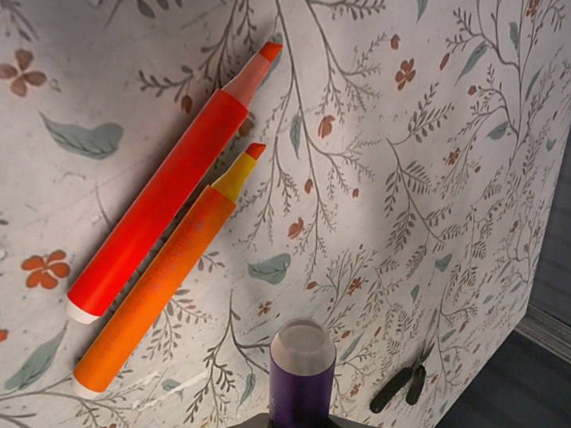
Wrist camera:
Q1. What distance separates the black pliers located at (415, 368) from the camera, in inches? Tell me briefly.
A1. I'd estimate 19.7 inches.

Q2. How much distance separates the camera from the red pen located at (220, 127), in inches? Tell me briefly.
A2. 7.0 inches or so.

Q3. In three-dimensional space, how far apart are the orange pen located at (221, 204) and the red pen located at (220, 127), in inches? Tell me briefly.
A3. My estimate is 1.3 inches.

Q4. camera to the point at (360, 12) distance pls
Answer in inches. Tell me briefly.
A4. Maybe 8.9 inches.

